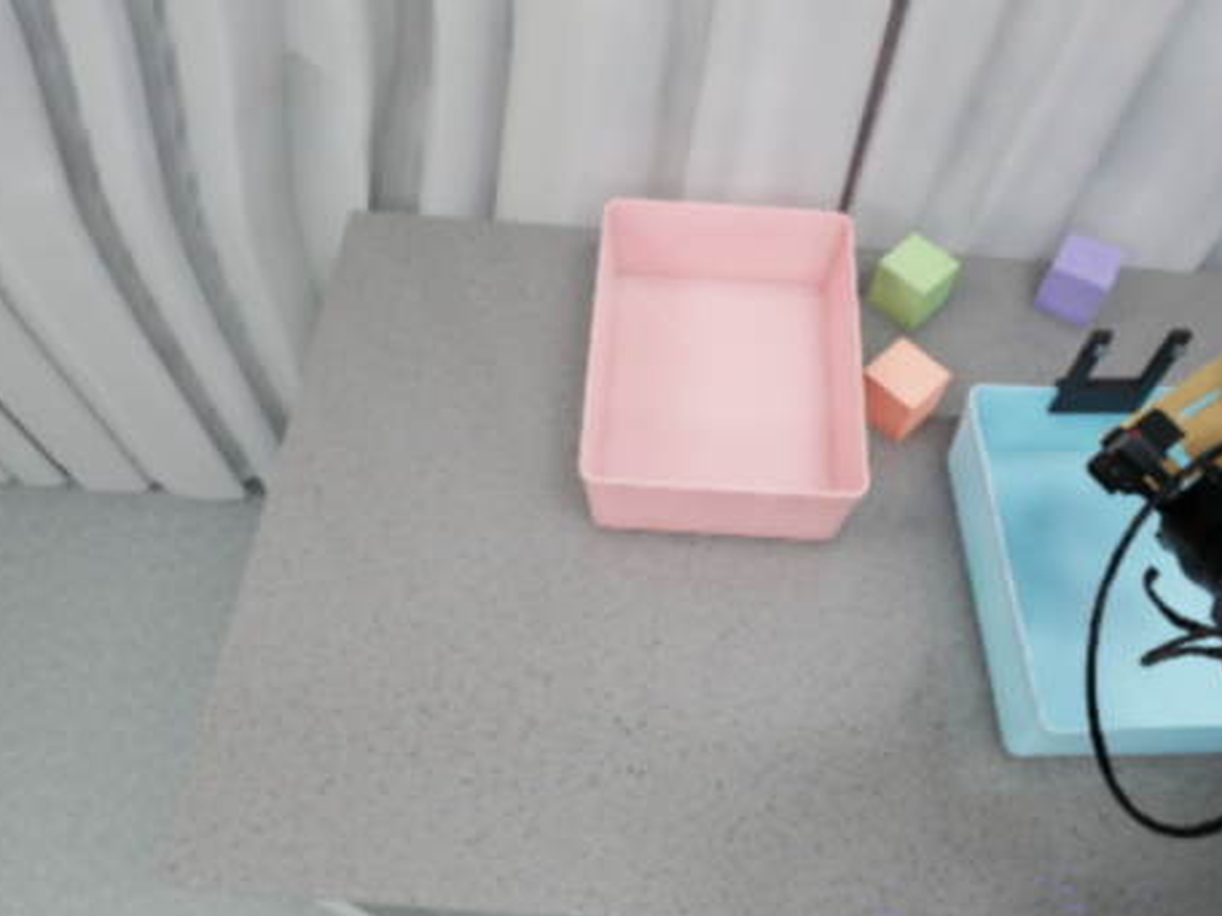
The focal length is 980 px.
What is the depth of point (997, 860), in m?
0.796
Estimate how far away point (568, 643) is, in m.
0.873
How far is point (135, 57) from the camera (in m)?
0.974
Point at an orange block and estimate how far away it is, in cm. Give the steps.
Location: (911, 388)
Opposite edges: (873, 361), (927, 416)
Size in the image = sqrt((927 - 873)**2 + (416 - 361)**2) = 77 px
True size ~ 8.0 cm
Distance = focal length * true size / size in the image = 980 * 8.0 / 77 = 101.8 cm
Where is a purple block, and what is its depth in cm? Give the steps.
Location: (1089, 261)
Opposite edges: (1050, 266), (1106, 294)
Size in the image = sqrt((1106 - 1050)**2 + (294 - 266)**2) = 63 px
True size ~ 6.3 cm
Distance = focal length * true size / size in the image = 980 * 6.3 / 63 = 98.0 cm
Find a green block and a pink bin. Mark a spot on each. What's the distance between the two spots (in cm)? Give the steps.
Green block: at (919, 278), depth ~ 101.1 cm
Pink bin: at (699, 307), depth ~ 105.5 cm
Gap in the image plane ~ 22.5 cm
Depth gap = 105.5 - 101.1 = 4.4 cm
Total distance = sqrt(gap in the image plane**2 + depth gap**2) = sqrt(22.5**2 + 4.4**2) = 22.9 cm
